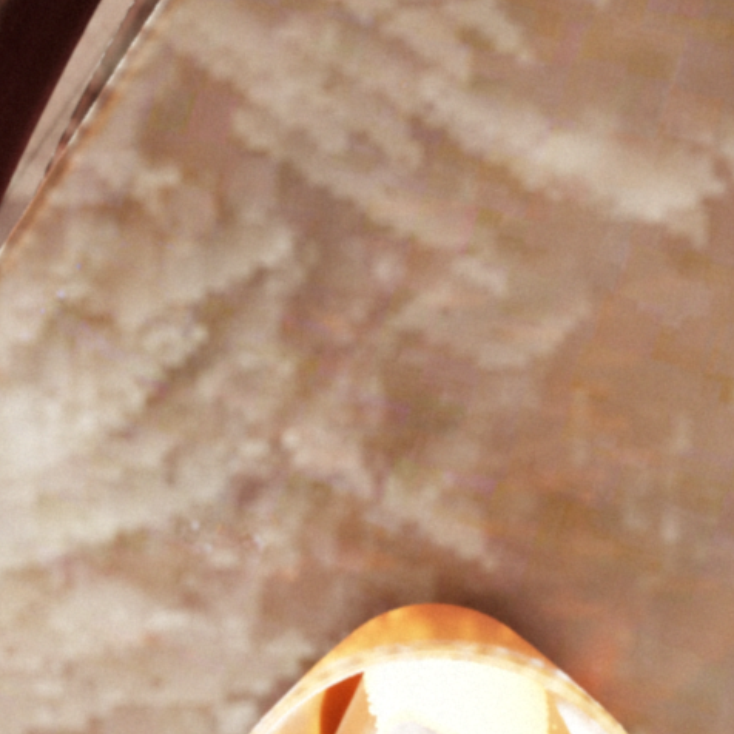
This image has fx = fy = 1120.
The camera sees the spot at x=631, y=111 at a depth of 258 millimetres.
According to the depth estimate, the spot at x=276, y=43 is 262 millimetres from the camera.
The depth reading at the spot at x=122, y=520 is 264 millimetres.
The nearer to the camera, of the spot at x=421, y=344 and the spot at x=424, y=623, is the spot at x=424, y=623.
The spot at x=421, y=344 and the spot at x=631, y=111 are 72 millimetres apart.
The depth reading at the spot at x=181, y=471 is 263 millimetres.
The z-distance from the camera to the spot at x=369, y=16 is 261 millimetres.
